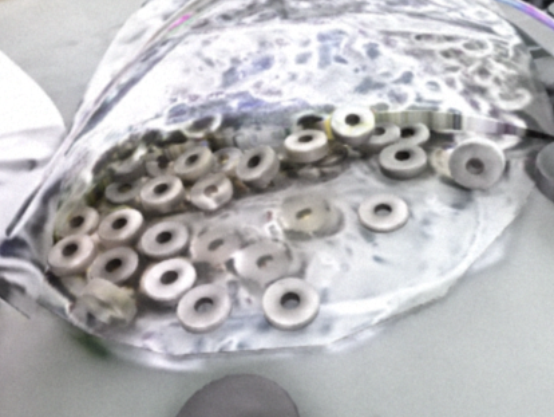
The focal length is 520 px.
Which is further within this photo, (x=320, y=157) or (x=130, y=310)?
(x=320, y=157)

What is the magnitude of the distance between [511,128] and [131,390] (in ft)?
0.578

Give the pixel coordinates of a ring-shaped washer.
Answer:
(181, 268)

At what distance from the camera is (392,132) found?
225mm

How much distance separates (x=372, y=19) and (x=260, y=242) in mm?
135

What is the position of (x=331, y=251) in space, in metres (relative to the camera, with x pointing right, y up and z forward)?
(0.019, -0.015, 0.188)

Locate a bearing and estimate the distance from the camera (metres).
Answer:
[186, 165], 0.230 metres

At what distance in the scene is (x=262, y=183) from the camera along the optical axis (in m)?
0.217

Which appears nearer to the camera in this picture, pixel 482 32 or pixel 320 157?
pixel 320 157

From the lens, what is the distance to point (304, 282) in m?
0.175

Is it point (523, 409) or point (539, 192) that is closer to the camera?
point (523, 409)

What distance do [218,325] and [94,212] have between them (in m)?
0.088

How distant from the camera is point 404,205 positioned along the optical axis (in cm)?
19.4

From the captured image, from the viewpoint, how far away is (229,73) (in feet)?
0.821

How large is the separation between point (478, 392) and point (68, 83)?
30.8 centimetres

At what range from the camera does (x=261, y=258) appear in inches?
7.54

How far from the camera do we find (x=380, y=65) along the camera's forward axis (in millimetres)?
237

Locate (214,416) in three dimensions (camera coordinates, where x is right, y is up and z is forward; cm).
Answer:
(-1.6, -5.4, 13.9)

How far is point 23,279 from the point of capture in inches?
7.29
